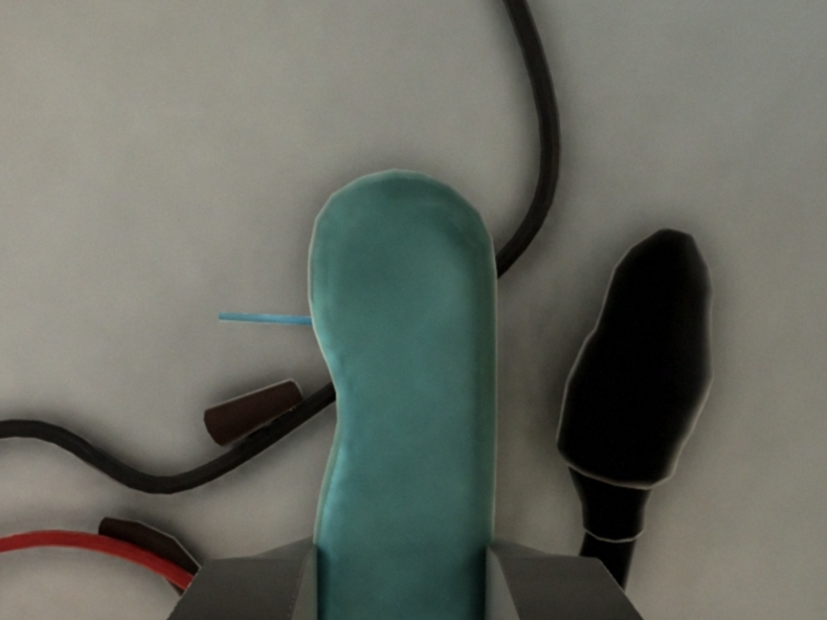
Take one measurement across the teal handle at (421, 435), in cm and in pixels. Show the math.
Actual size ≈ 2.2 cm
Edges: (334, 435), (497, 435)
Apparent size = 497 − 334 = 163 px
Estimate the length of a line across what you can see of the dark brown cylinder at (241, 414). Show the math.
Actual size ≈ 1.7 cm
Edges: (207, 432), (299, 386)
Apparent size = √((299 − 207)² + (432 − 386)²) = 103 px
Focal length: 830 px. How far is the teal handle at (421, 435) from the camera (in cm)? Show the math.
Distance = focal length × actual size ÷ apparent size = 830 × 2.2 ÷ 163 = 11.2 cm
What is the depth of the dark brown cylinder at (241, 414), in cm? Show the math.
Distance = focal length × actual size ÷ apparent size = 830 × 1.7 ÷ 103 = 13.7 cm
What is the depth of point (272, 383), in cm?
14.6
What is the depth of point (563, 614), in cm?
8.3
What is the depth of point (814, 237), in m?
0.142
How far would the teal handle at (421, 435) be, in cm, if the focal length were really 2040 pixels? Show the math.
Distance = focal length × actual size ÷ apparent size = 2040 × 2.2 ÷ 163 = 27.5 cm
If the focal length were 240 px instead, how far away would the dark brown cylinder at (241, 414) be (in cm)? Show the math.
Distance = focal length × actual size ÷ apparent size = 240 × 1.7 ÷ 103 = 4.0 cm
